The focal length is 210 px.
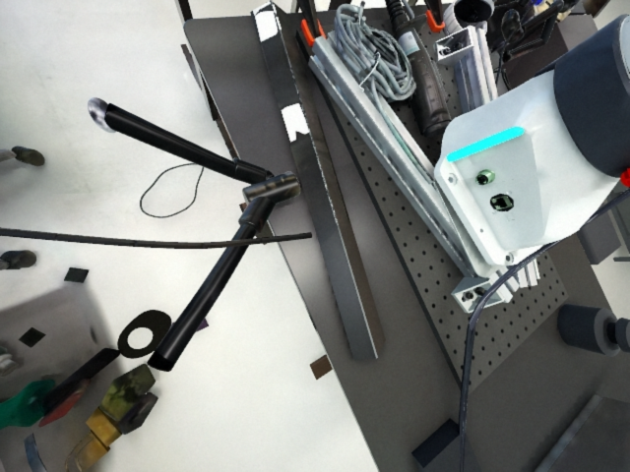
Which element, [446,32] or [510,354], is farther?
[446,32]

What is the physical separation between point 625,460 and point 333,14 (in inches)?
31.94

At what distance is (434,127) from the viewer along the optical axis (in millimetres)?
325

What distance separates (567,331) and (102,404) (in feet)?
4.31

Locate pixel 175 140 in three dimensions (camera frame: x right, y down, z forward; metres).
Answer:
(-0.118, -0.081, 0.174)

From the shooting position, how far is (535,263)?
325 millimetres

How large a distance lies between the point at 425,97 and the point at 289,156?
235 millimetres

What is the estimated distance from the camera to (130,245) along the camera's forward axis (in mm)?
126

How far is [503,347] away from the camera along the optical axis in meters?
0.34

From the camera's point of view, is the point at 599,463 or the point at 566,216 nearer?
the point at 566,216

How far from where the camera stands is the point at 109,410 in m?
0.72

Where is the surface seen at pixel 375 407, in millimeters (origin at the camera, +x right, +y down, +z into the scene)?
(81, 231, 277)

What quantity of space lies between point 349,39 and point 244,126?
0.17m

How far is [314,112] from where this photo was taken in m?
0.31

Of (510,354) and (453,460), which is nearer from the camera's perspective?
(453,460)

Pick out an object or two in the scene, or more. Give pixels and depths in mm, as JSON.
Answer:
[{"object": "dark grey stepped cylinder", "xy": [577, 327], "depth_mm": 369}, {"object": "long dark grey bar", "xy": [336, 246], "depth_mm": 276}]

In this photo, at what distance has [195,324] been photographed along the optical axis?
0.16m

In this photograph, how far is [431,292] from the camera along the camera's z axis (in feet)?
1.03
